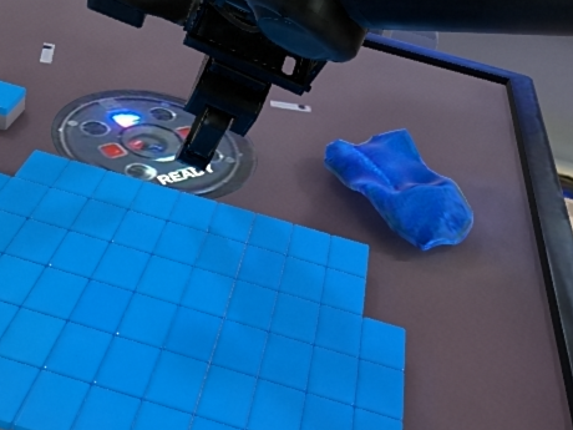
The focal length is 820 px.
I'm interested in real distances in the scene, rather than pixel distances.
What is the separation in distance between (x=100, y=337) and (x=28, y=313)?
57mm

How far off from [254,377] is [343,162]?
13.07 inches

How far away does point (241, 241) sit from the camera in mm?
733

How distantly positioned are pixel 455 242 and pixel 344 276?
0.538ft

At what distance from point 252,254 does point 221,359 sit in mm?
135

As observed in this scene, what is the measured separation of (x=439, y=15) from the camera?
394 millimetres

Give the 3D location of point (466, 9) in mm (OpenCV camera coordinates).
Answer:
(81, -93, 381)

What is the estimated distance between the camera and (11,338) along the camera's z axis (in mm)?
572

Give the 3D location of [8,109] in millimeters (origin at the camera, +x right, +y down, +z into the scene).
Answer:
(-285, -108, 818)

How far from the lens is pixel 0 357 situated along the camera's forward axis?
1.825 feet

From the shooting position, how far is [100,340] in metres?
0.592

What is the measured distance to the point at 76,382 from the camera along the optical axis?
1.823ft

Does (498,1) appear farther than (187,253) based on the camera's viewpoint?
No

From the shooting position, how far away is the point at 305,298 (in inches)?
27.23

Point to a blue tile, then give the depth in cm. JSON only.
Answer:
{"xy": [50, 167], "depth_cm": 75.0}

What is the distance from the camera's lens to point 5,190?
0.706 m
